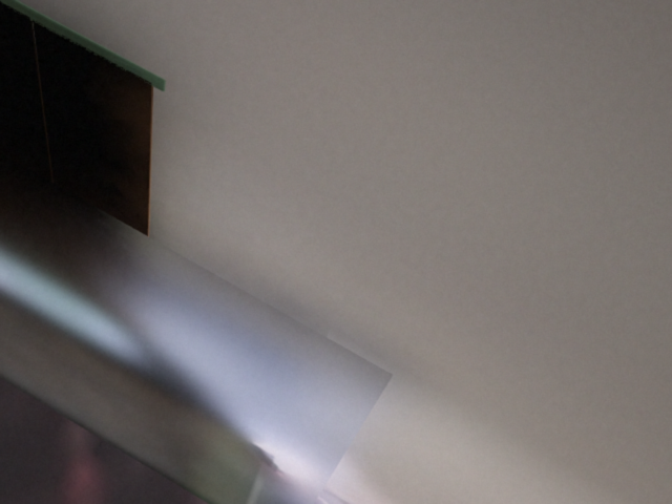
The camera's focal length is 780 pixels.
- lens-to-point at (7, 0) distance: 145 centimetres
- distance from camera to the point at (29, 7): 144 centimetres
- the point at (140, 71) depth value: 142 centimetres
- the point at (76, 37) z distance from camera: 144 centimetres
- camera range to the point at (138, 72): 143 centimetres
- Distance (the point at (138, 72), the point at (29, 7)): 24 centimetres
